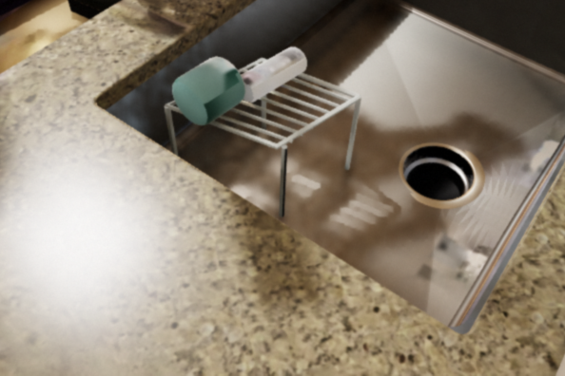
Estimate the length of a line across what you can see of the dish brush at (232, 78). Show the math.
Actual span ≈ 14.0 cm
Endpoints: (177, 107), (296, 47)
Apparent span = √((296 − 177)² + (107 − 47)²) = 133 px
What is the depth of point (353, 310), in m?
0.454
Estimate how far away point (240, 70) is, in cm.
66.5
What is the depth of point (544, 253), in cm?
50.0
